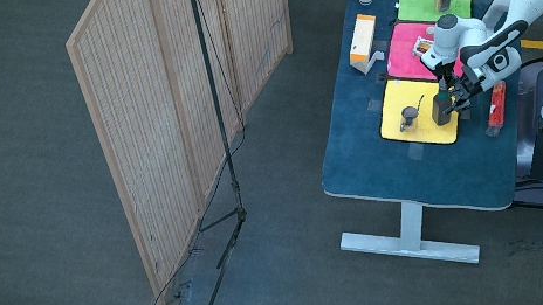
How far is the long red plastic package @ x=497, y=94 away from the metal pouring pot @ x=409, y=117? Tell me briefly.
It's about 35 centimetres.
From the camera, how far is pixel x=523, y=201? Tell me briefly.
Depth: 481 centimetres.
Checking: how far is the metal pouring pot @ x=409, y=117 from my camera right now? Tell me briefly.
Maybe 441 centimetres.
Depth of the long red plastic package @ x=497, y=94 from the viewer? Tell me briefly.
Maybe 442 centimetres.
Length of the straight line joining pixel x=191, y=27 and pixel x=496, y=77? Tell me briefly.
My estimate is 115 centimetres.
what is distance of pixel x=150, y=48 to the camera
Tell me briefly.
About 404 centimetres from the camera.
